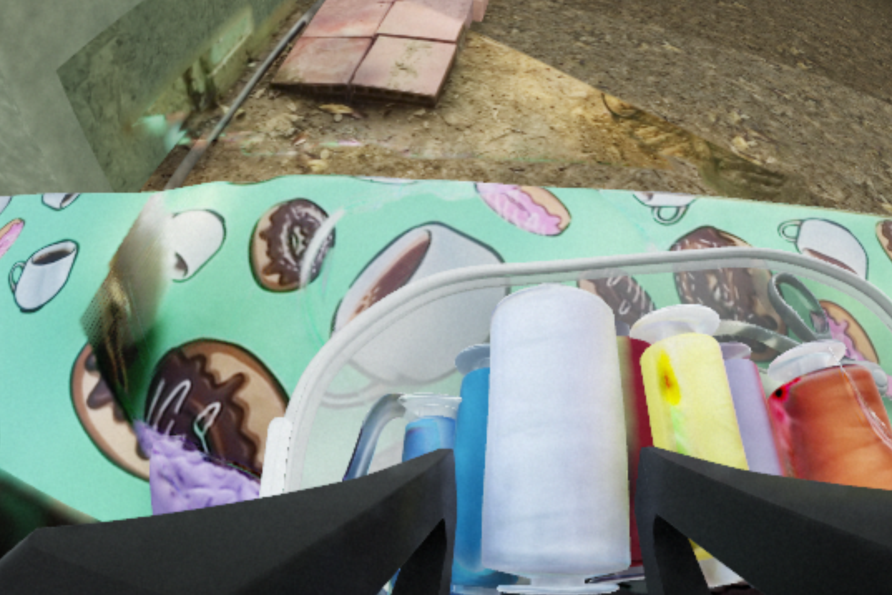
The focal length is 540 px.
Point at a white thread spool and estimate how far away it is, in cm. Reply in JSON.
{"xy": [577, 446], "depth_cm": 9.4}
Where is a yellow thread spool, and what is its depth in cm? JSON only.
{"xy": [698, 366], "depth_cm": 11.4}
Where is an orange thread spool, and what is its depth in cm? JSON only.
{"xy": [849, 434], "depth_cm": 10.4}
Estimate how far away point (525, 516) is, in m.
0.088
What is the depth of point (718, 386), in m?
0.112
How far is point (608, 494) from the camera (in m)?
0.092
